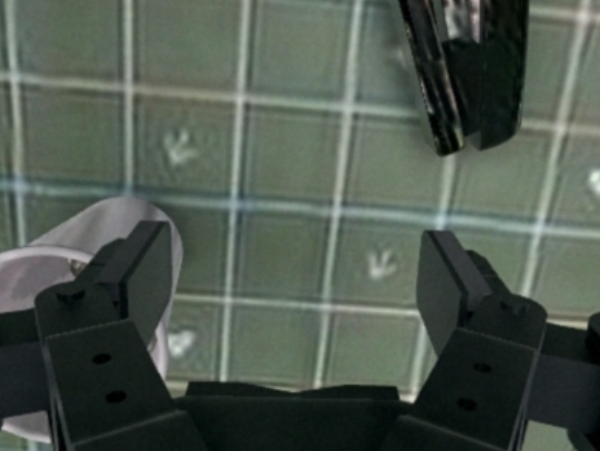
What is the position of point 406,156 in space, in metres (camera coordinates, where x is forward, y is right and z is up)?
(0.264, 0.049, 0.032)

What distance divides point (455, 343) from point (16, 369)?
0.242ft

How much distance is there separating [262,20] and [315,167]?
0.068 metres

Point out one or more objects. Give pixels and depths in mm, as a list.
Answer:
- black stapler (488,0): 213 mm

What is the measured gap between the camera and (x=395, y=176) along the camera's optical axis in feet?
0.879

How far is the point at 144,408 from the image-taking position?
7.3 centimetres

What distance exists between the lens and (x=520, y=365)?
84 mm

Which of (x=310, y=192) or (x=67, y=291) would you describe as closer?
(x=67, y=291)

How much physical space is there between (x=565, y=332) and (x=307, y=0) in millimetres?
179

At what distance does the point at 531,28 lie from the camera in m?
0.244

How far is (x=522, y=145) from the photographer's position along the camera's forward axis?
0.862 ft

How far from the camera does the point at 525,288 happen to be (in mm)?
288

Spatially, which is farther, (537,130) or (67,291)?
(537,130)

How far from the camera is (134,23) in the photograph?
0.244 m

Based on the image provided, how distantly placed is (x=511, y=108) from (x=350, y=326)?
131mm

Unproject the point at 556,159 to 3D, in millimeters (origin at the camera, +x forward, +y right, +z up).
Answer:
(265, 118, 30)

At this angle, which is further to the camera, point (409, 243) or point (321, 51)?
point (409, 243)

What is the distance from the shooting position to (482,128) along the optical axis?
0.757ft
